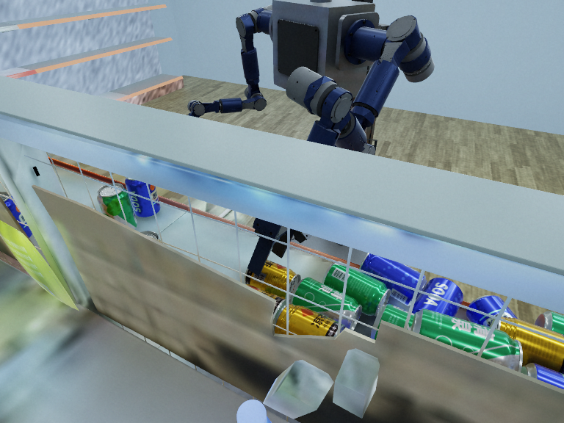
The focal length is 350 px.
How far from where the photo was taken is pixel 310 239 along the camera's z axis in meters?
1.70

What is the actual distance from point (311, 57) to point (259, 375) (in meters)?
0.91

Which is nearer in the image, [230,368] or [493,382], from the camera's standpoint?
[493,382]

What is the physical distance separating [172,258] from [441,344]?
0.31 metres

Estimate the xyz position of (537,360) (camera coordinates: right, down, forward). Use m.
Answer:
(0.339, 0.198, 0.466)

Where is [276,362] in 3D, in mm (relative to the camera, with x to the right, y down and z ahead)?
(-7, 194, 451)

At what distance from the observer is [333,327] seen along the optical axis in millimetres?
487

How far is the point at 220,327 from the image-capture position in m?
0.47

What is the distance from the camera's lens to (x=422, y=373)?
1.079 ft

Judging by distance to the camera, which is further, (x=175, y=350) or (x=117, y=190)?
(x=117, y=190)

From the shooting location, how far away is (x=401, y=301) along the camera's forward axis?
652 millimetres

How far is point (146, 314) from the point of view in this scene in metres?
0.57

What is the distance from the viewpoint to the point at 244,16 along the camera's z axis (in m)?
1.32

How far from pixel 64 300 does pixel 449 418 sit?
63.3 centimetres

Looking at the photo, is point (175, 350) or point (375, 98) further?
point (375, 98)

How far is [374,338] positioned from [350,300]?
9.8 cm

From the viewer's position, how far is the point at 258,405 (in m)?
0.36
